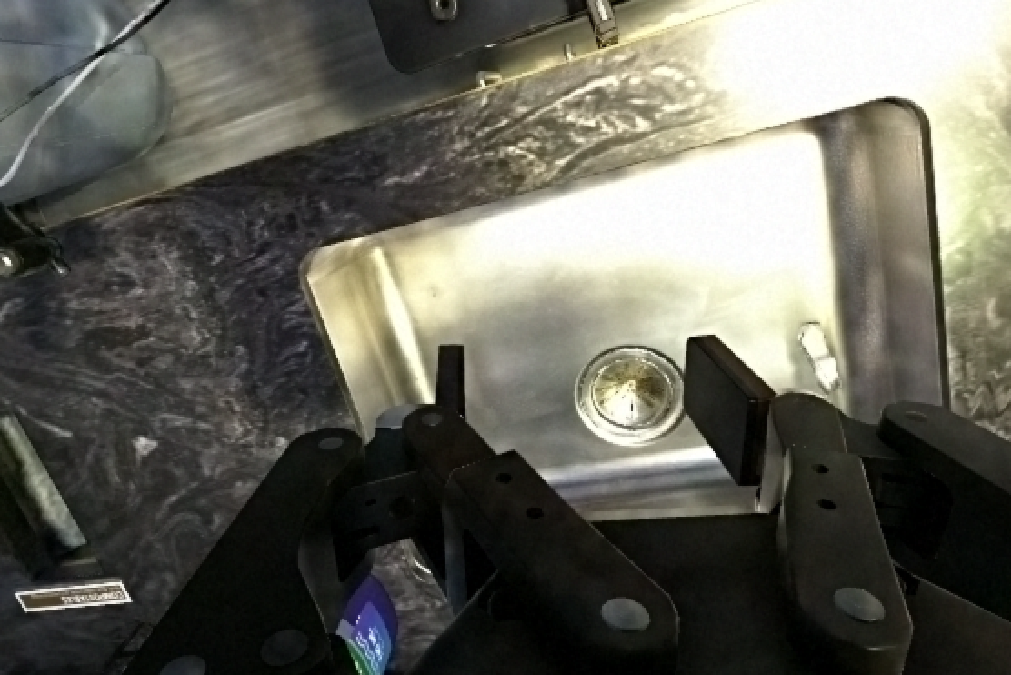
breadth of the sink strainer ... 8.7 cm
the sink strainer depth from viewpoint ... 74.8 cm
